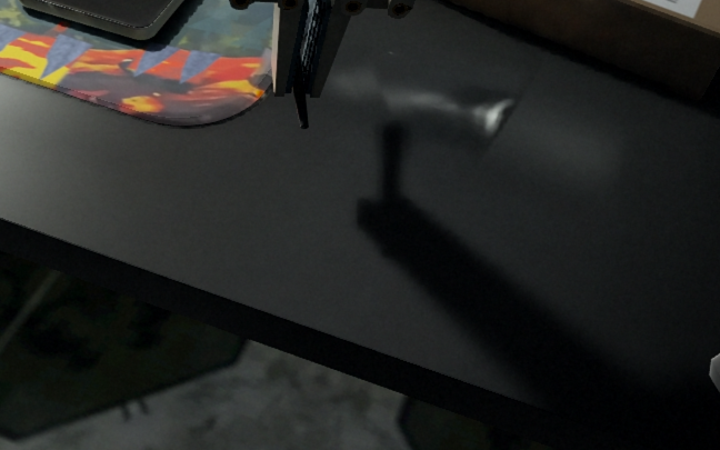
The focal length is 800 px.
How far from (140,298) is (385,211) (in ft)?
0.38

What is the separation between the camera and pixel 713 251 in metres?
0.37

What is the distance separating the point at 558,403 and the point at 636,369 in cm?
3.9

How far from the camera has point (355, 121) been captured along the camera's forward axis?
1.307 feet

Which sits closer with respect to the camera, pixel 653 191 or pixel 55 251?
pixel 55 251

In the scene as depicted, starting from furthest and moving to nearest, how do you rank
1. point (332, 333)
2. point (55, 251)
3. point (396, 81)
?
point (396, 81) > point (55, 251) > point (332, 333)

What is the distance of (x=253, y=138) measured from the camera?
383 millimetres

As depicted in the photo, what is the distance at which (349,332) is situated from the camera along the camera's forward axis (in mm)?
319

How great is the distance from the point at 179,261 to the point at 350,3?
12.6 centimetres

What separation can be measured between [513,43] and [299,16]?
182 mm

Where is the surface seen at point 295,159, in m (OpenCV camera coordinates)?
(-0.031, -0.031, 0.377)

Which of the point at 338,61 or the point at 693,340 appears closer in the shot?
the point at 693,340

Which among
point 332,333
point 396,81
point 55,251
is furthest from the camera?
point 396,81

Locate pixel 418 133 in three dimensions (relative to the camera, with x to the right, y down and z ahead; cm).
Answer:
(2.9, -4.5, 39.8)

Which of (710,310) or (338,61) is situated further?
(338,61)

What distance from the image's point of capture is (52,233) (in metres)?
0.34

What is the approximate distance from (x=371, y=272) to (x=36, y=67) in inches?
7.93

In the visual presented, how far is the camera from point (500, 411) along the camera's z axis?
12.47 inches

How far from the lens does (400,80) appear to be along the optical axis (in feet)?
1.39

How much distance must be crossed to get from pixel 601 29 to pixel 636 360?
7.74 inches

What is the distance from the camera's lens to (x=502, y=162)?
39.1 centimetres

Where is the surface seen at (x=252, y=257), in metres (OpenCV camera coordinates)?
(-0.045, 0.014, 0.338)

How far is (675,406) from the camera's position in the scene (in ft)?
1.03
